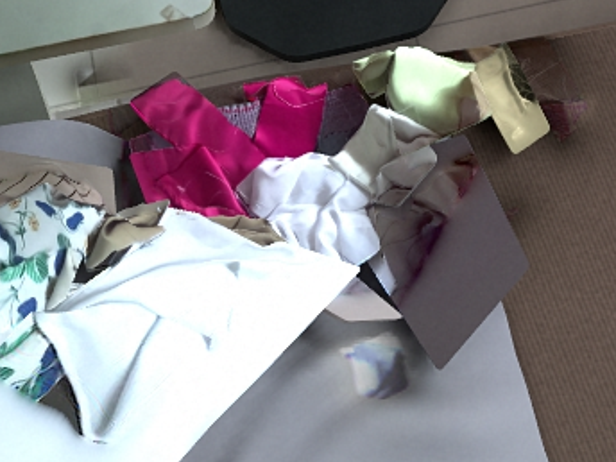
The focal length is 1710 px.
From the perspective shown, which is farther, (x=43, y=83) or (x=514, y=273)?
(x=43, y=83)

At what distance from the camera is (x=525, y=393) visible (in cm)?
247.8

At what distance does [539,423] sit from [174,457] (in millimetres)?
628

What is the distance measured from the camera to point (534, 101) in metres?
2.61

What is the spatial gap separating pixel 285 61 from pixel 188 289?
3.207 feet

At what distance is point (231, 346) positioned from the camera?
7.200ft

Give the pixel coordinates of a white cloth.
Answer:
(194,335)

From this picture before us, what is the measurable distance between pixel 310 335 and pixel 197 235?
241 mm

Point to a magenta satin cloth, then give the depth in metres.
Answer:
[192,185], 2.548 metres

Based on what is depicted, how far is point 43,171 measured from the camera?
92.26 inches

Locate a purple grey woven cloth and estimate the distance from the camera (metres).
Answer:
(346, 97), 2.621 metres

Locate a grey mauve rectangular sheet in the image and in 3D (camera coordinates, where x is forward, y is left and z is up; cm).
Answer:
[428, 237], at (249.5, -17.5, -0.9)

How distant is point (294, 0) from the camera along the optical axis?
312.6cm

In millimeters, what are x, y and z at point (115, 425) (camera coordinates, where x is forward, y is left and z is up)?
(2103, 237, -239)

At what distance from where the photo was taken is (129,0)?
230.6 centimetres

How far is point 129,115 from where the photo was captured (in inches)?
105.90

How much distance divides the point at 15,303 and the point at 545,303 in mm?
805

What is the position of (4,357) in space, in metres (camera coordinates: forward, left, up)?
(2.143, 0.382, -0.159)

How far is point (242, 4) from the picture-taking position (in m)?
3.12
